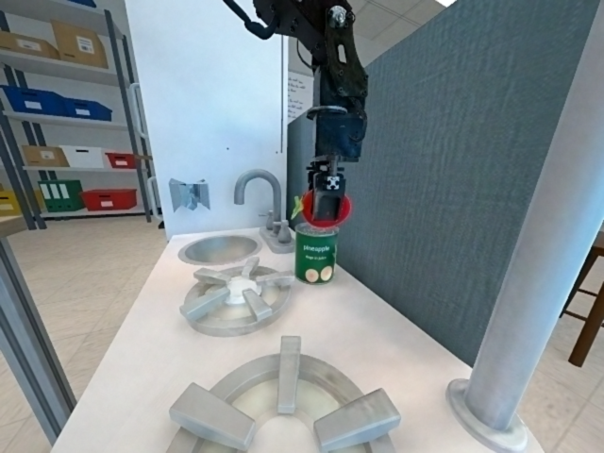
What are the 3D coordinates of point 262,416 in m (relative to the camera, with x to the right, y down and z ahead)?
(-0.025, 0.124, 0.125)

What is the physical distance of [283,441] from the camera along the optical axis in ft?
0.368

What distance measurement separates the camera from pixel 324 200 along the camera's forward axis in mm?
195

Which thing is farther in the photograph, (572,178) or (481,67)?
(481,67)

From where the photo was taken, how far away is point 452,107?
17.7cm

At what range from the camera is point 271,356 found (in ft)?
0.540

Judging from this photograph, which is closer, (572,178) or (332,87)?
(572,178)

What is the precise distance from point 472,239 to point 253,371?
21.7 cm

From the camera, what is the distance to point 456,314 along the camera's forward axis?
0.188 m

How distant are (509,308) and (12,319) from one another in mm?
551

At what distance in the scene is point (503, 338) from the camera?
115 millimetres

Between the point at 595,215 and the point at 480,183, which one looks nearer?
the point at 595,215

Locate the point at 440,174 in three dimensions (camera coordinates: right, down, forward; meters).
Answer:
(0.138, -0.052, 0.191)

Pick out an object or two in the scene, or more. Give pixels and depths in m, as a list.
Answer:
- red toy (303, 204): 0.215 m
- spout (237, 193): 0.383 m
- tin can (313, 239): 0.268 m

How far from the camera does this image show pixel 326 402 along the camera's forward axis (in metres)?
0.140

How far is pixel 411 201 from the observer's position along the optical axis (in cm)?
22.2

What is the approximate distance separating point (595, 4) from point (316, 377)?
29.1cm
